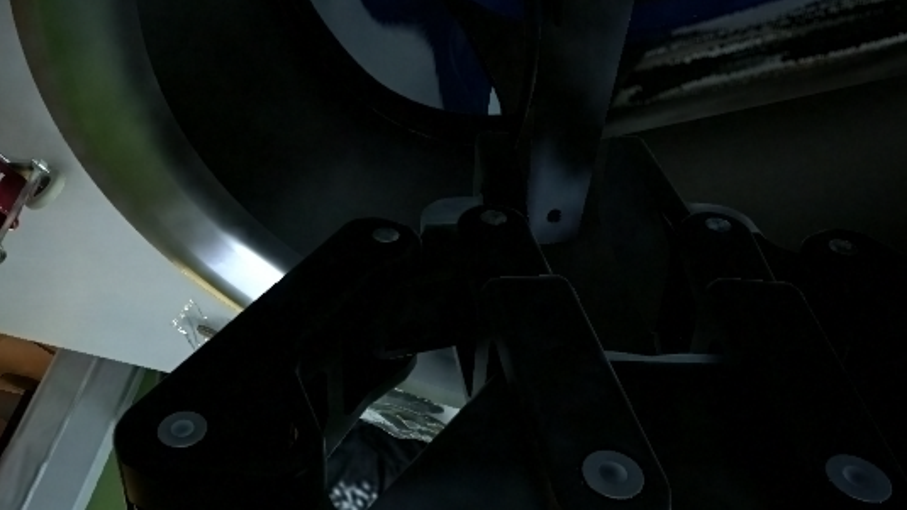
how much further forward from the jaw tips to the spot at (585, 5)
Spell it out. Six millimetres
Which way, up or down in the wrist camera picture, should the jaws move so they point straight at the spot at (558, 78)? Up
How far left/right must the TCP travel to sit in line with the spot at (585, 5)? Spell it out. Four millimetres right
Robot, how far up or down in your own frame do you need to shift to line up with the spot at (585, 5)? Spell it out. Thirty-six millimetres up
